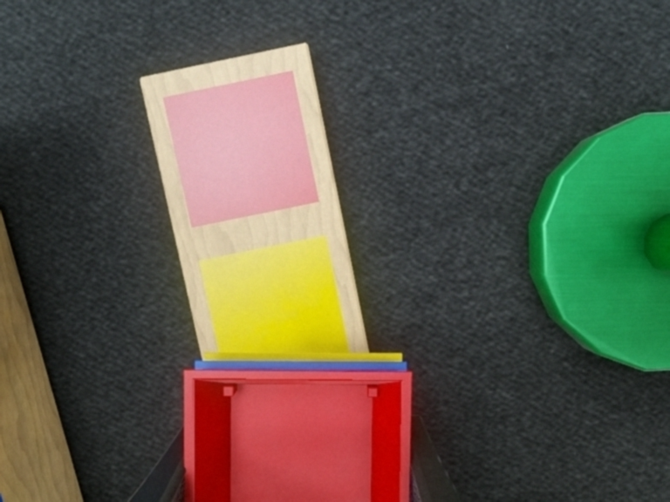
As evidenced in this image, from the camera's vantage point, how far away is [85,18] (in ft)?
0.530

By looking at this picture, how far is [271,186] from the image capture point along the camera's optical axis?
15.7cm

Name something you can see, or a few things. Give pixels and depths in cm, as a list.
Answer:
- rectangular board (268, 274): 15.9 cm

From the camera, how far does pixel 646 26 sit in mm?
160

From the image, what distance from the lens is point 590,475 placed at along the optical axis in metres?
0.171

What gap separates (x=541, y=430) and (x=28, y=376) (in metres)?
0.222

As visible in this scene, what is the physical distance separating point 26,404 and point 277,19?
0.623 feet

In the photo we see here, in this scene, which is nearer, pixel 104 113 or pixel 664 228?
pixel 664 228

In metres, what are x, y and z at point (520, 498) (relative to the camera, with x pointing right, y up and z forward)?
(0.084, -0.112, 0.172)

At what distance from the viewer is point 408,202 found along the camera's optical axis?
0.542ft

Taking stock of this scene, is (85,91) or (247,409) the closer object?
(247,409)

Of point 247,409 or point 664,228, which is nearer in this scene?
point 247,409

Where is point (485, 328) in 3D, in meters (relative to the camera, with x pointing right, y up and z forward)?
(0.066, -0.034, 0.168)

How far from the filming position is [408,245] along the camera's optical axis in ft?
0.545

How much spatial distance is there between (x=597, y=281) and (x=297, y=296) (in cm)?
12.1

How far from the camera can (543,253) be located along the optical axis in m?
0.152

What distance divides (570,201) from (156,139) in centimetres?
16.8

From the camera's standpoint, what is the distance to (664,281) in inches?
5.98
